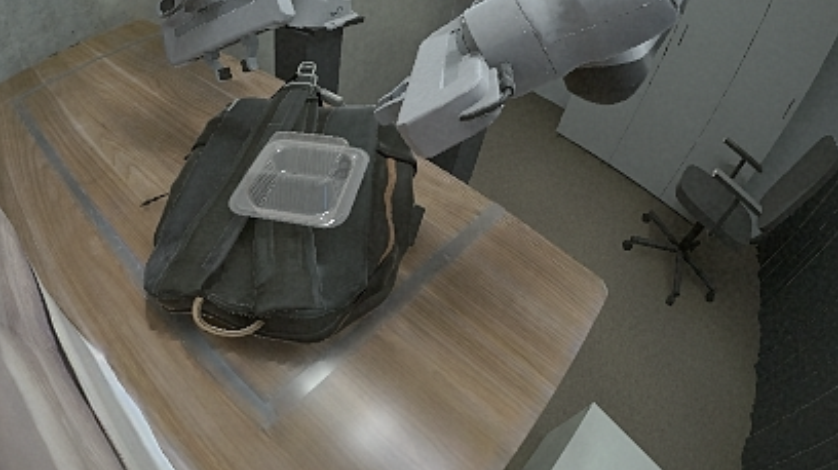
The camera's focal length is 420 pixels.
Input: how far away is the clear clamshell container @ [296, 181] from the camera in this shot
Give it in cm.
Output: 43.0 centimeters
Input: How wide is the clear clamshell container @ [296, 181] in cm?
Output: 12.5 centimeters
